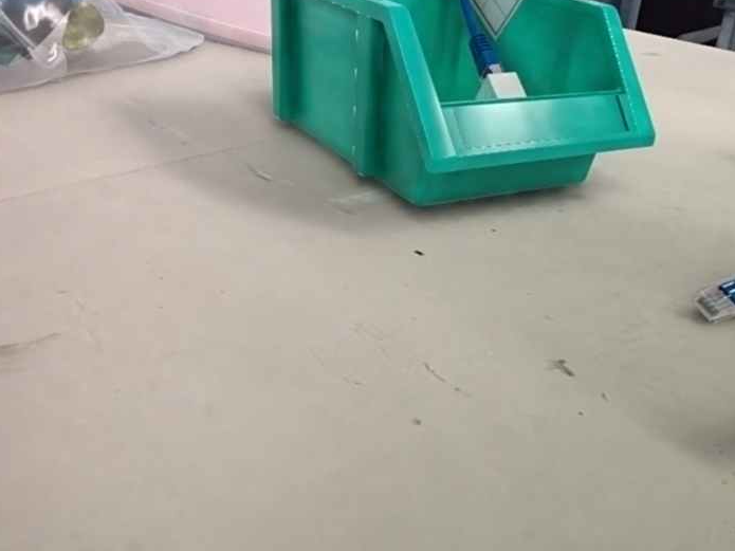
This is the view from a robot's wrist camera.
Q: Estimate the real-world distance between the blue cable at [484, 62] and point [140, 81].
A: About 206 millimetres apart.
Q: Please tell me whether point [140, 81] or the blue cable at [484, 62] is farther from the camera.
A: Point [140, 81] is farther.
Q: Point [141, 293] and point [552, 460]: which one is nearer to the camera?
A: Point [552, 460], I think.
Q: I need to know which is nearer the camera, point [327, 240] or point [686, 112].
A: Should be point [327, 240].
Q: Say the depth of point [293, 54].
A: Somewhere near 422 millimetres.
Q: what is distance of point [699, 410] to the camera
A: It's about 226 millimetres away.
